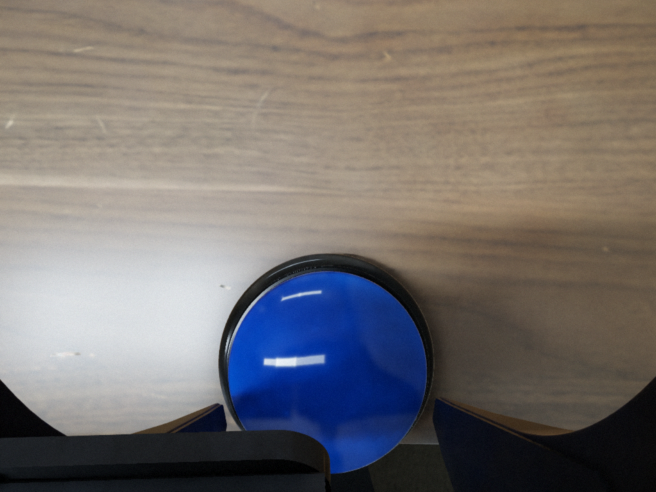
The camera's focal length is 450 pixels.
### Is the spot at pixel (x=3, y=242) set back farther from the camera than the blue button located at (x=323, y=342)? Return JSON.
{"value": true}

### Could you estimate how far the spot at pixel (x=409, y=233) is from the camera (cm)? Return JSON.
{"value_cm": 20.0}

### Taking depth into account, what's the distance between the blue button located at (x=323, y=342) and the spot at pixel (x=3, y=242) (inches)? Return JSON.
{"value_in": 5.9}

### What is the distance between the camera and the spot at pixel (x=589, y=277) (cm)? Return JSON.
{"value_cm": 20.0}

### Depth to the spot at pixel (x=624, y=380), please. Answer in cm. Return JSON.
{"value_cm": 19.7}

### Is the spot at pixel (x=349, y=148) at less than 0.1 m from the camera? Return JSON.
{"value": false}

